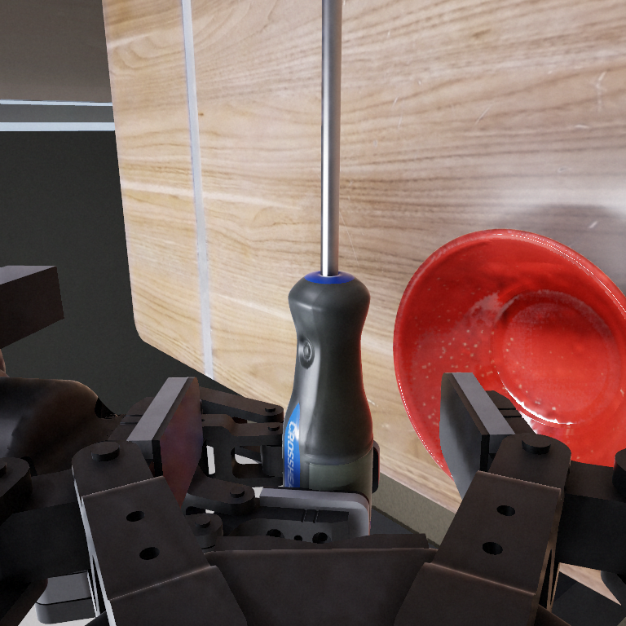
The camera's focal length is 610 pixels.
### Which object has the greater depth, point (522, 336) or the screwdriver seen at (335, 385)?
point (522, 336)

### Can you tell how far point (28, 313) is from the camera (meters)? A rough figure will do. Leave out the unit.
0.26

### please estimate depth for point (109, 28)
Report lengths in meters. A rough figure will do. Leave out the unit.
0.76

